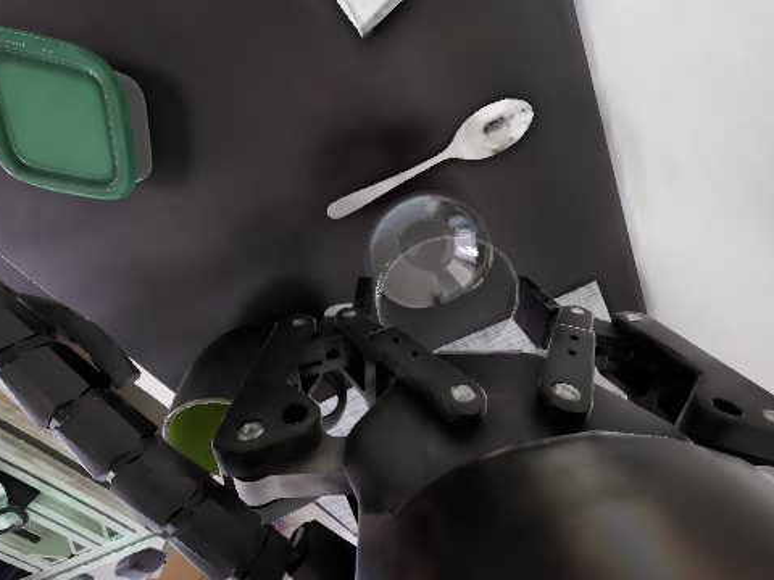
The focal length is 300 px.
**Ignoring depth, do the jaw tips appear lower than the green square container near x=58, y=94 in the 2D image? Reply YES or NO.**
YES

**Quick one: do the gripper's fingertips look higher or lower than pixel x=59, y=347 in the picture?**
higher

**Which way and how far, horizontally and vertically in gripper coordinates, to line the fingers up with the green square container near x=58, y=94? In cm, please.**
23.5 cm to the left, then 10.2 cm up

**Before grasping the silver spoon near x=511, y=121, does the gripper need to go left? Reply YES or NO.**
NO

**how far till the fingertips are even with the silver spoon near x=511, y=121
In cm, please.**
10.1 cm

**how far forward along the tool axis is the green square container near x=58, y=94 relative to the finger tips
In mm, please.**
75 mm

